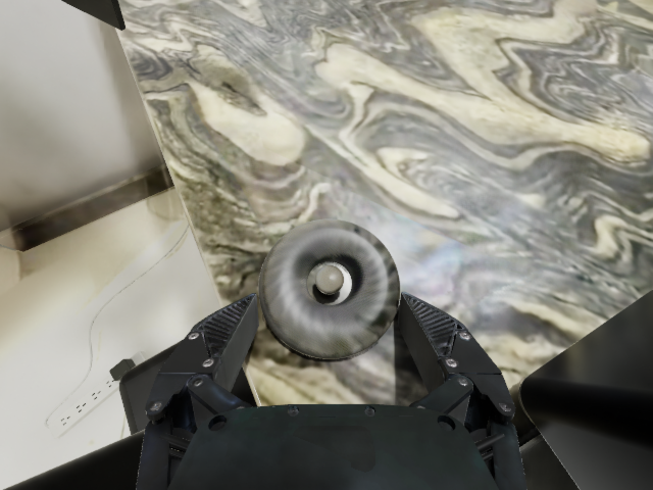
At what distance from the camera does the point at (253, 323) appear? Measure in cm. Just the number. 17.5
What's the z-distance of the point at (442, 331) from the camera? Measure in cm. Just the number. 14.2
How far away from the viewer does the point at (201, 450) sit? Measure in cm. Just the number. 7.1
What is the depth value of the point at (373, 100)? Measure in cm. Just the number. 27.8
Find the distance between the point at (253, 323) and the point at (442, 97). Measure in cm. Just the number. 29.1
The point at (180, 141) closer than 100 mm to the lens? No
